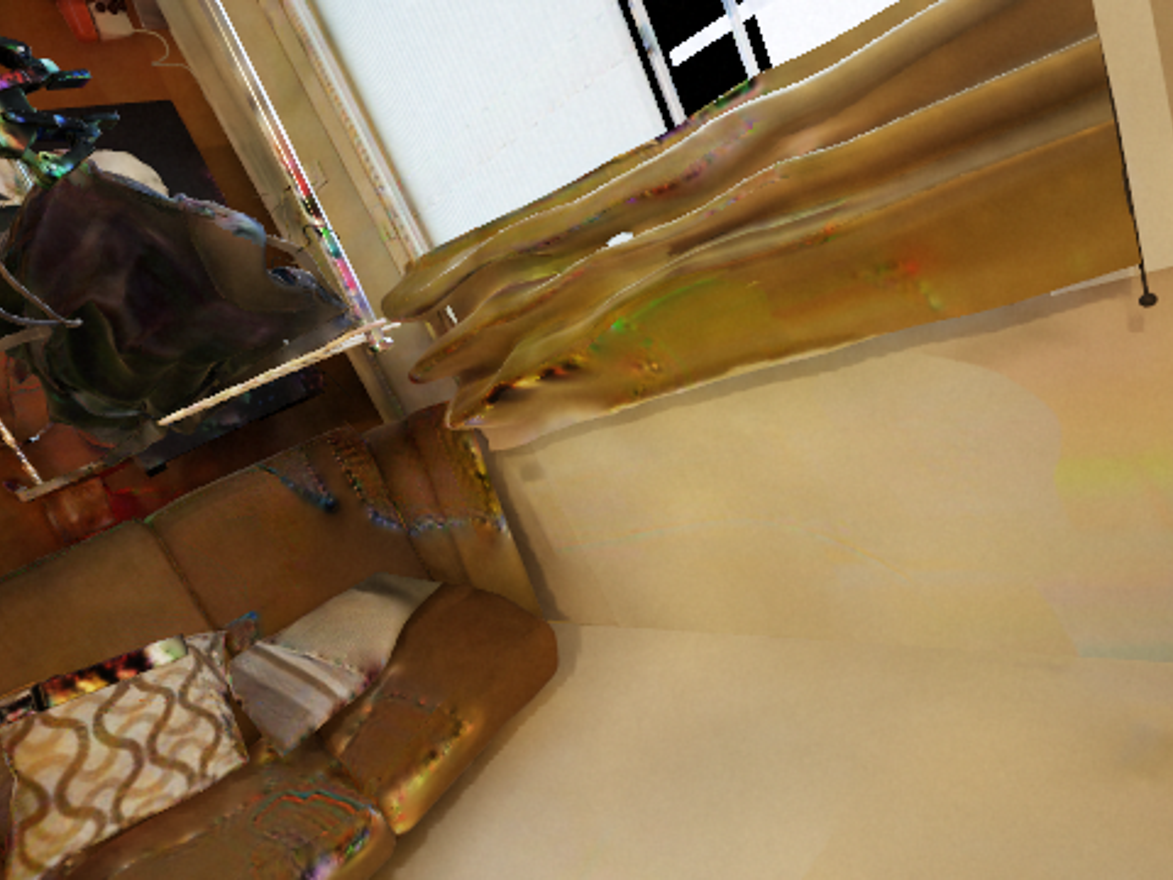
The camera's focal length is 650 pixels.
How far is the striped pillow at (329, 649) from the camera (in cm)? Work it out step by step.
Physical span ≈ 57.0 cm
Edges: (248, 716), (415, 579)
Span in the image = √((415 - 248)² + (716 - 579)²) = 216 px
Depth = focal length · physical span / span in the image = 650 · 57.0 / 216 = 171.5 cm
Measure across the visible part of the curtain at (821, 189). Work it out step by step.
Physical span ≈ 157.1 cm
Edges: (386, 315), (1111, 107)
Span in the image = √((1111 - 386)² + (315 - 107)²) = 754 px
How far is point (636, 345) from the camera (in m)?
1.49
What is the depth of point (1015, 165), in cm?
92.0
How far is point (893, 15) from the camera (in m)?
0.97
